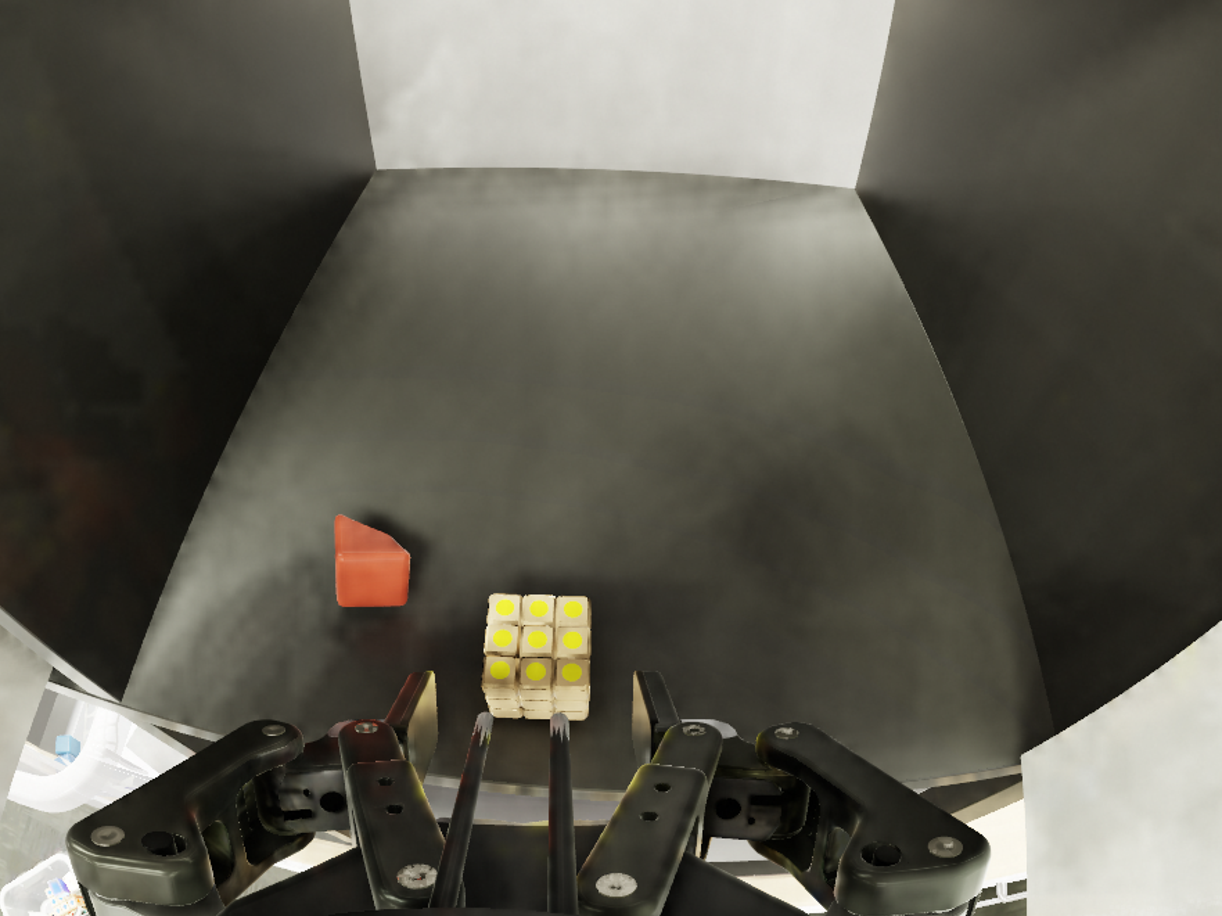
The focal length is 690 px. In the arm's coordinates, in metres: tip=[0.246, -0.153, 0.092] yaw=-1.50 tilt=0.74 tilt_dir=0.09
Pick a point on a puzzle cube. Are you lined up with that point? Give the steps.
Puzzle cube: at (538, 633)
Spot straight below the gripper: (539, 736)
Error right in the picture ≈ 0.001 m
Error up in the picture ≈ 0.023 m
Picture right, in the arm's axes = (cos(yaw), sin(yaw)) = (cos(-1.50), sin(-1.50)) = (0.071, -0.997)
Picture up, in the arm's axes = (-sin(yaw), cos(yaw)) = (0.997, 0.071)
Move = error right · picture right + error up · picture up = 0.001 · (0.071, -0.997) + 0.023 · (0.997, 0.071) = (0.023, 0.001) m
Target = tip + move = (0.246, -0.153) + (0.023, 0.001) = (0.269, -0.152) m
Length of the move = √(0.023² + 0.001²) = 0.023 m
Lined up (within 0.02 m)? 0.023 ≥ 0.02, so no
